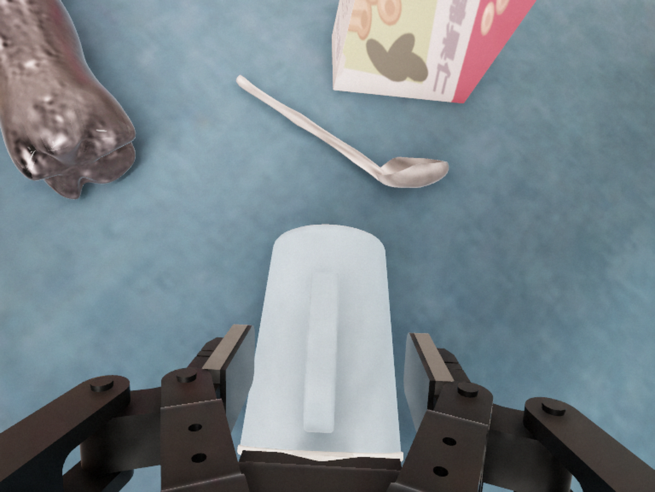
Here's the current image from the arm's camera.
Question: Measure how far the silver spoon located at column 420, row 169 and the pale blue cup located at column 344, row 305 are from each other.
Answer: 12.0 cm

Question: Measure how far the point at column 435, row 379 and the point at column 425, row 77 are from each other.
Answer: 25.5 cm

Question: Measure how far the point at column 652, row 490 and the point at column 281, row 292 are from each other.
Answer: 16.6 cm

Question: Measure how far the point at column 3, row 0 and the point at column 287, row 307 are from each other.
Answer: 23.0 cm

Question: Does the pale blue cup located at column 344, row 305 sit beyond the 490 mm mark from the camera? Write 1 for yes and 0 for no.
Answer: 0

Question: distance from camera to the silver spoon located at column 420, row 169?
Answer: 28.6 cm

